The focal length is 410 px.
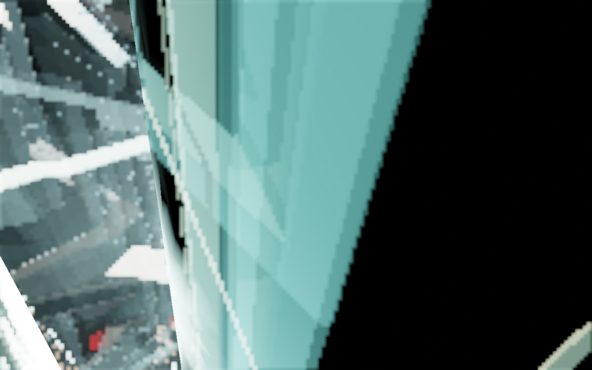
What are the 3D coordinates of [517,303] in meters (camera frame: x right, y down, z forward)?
(0.040, 0.021, 0.073)

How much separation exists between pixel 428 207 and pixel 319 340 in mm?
74

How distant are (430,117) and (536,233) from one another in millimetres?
26

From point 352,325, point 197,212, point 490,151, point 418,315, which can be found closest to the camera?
point 490,151

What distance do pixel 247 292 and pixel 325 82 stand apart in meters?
0.106

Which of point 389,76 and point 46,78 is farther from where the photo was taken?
point 46,78

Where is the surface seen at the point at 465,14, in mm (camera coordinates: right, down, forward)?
(25, -26, 62)

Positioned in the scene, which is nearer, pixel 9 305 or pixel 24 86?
pixel 9 305

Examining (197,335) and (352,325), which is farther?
(197,335)

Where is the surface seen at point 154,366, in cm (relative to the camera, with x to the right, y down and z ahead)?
(-10.5, 13.4, 30.3)

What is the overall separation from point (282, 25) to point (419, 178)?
4.6 centimetres

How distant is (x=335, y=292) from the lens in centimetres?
11.7

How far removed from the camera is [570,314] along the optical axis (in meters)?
0.066

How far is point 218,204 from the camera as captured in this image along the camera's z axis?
0.514 feet

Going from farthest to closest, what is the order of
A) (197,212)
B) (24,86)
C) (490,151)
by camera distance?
(197,212) → (24,86) → (490,151)

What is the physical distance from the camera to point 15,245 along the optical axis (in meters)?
0.175

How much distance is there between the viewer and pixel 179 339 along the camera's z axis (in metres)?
0.297

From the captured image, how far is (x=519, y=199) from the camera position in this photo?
66mm

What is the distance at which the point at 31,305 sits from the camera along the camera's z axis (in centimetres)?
19.8

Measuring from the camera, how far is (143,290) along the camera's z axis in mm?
247

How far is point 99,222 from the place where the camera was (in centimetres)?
19.7

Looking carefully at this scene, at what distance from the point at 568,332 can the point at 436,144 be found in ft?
0.124

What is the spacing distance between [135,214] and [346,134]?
0.504 feet
